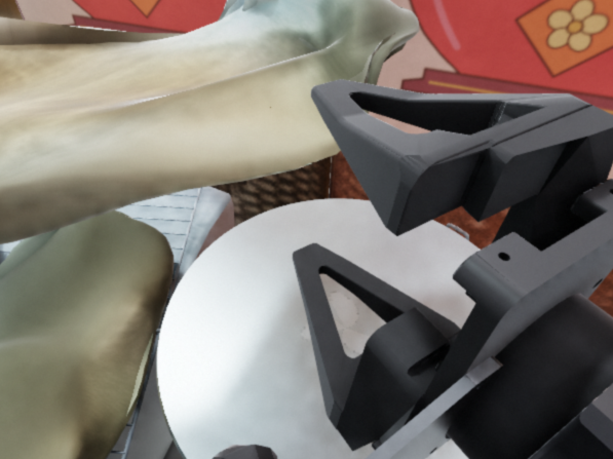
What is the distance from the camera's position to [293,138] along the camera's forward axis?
237 mm

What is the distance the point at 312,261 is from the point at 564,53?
410 millimetres

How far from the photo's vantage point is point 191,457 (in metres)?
0.335

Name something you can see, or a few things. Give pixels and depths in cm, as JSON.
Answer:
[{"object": "oven mitt", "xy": [17, 147], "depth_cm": 16.4}]

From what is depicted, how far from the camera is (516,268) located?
4.00 inches

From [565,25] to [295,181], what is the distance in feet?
1.311

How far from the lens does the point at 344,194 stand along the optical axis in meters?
0.721

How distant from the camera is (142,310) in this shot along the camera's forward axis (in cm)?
48.8

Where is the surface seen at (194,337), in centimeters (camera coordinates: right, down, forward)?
(-9.8, 9.4, 40.1)

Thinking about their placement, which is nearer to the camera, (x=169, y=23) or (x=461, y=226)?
(x=169, y=23)

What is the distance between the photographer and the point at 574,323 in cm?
12.2

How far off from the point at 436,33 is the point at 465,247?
233 millimetres

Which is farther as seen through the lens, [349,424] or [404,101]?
[349,424]

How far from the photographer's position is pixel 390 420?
0.153 m

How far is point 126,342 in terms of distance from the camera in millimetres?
464

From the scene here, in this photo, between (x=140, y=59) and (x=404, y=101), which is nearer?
(x=404, y=101)

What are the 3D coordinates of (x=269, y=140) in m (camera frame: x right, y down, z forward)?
(-0.019, -0.044, 0.229)

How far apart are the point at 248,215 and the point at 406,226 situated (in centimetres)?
73.0
